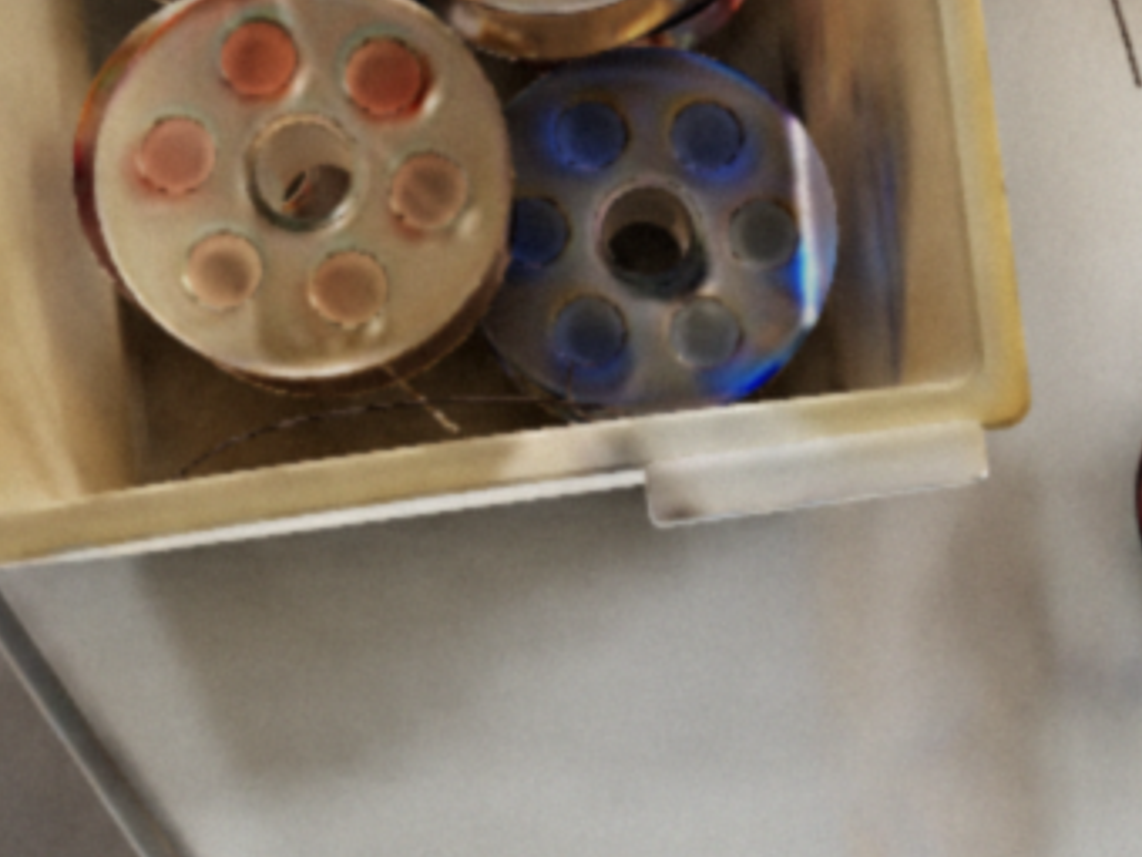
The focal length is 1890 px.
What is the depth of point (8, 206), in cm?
11.6
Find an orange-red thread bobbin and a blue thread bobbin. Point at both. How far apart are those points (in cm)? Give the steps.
Orange-red thread bobbin: at (408, 203), depth: about 11.9 cm
Blue thread bobbin: at (633, 129), depth: about 13.0 cm
Gap in the image plane: about 1.5 cm
Depth gap = 13.0 - 11.9 = 1.1 cm
Distance = sqrt(gap in the image plane^2 + depth gap^2) = sqrt(1.5^2 + 1.1^2) = 1.9 cm
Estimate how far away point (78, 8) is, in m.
0.14
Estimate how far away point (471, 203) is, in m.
0.12
